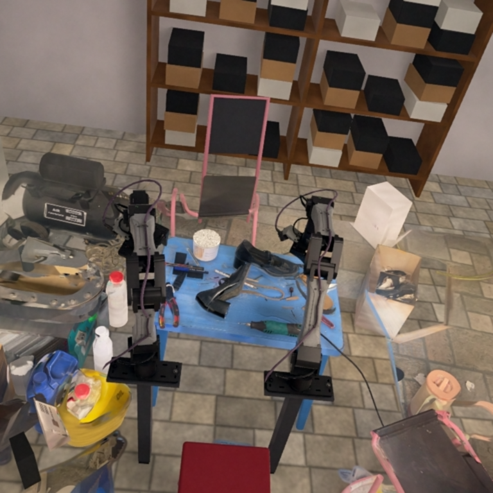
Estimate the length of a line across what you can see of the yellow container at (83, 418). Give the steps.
Real size ≈ 28.7 cm
Opposite edges: (72, 446), (103, 373)
Apparent size = √((103 − 72)² + (446 − 373)²) = 79 px
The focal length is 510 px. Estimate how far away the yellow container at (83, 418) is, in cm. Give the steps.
Depth = focal length × real size / apparent size = 510 × 28.7 / 79 = 185.3 cm
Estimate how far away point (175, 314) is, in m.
1.67
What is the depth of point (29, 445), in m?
1.64
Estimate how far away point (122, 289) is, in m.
2.14
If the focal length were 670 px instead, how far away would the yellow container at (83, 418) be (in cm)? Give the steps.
Depth = focal length × real size / apparent size = 670 × 28.7 / 79 = 243.4 cm
